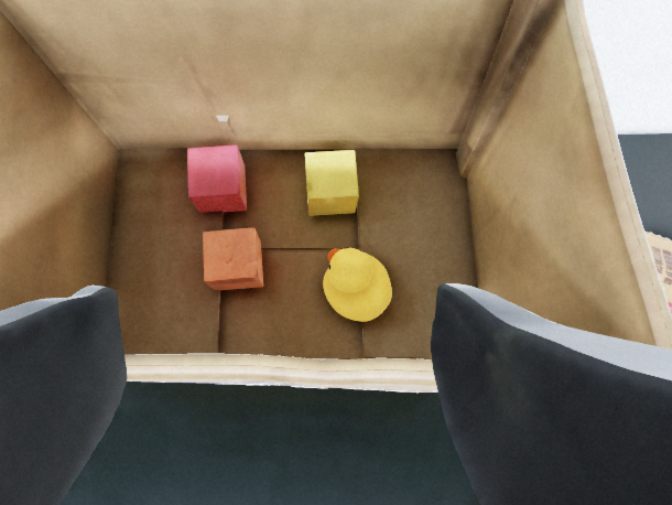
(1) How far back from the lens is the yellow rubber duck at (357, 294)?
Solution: approx. 0.311 meters
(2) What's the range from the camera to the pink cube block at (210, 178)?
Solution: approx. 0.317 meters
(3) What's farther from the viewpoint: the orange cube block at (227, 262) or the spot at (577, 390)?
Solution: the orange cube block at (227, 262)
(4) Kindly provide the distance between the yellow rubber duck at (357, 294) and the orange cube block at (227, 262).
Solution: approx. 0.088 meters
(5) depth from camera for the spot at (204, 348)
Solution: approx. 0.318 meters
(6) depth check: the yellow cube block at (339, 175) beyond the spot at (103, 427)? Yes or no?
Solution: yes
